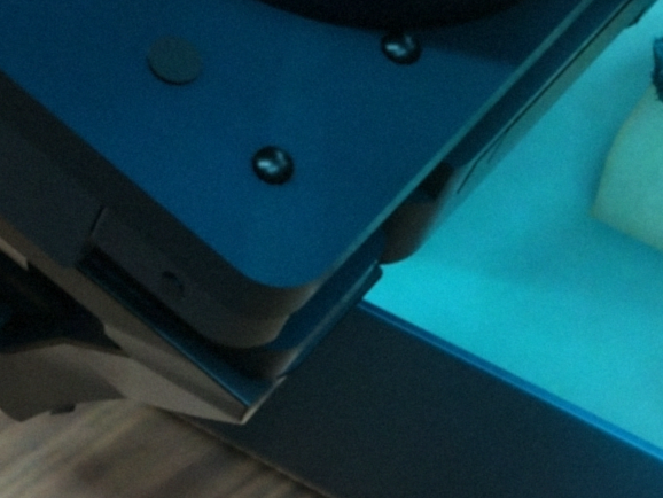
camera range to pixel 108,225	31.6 cm
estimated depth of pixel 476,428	39.3 cm
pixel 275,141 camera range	31.5 cm
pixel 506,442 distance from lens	39.1 cm
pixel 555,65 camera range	33.7 cm
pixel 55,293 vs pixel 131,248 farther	pixel 55,293
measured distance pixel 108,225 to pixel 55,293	7.8 cm
